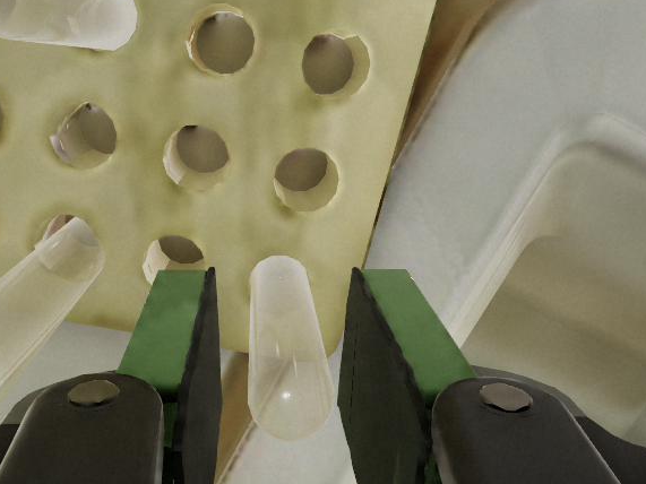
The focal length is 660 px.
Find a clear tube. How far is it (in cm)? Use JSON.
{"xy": [295, 414], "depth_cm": 8.0}
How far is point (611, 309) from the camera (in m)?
0.341
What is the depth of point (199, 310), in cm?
8.2
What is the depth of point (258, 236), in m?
0.126
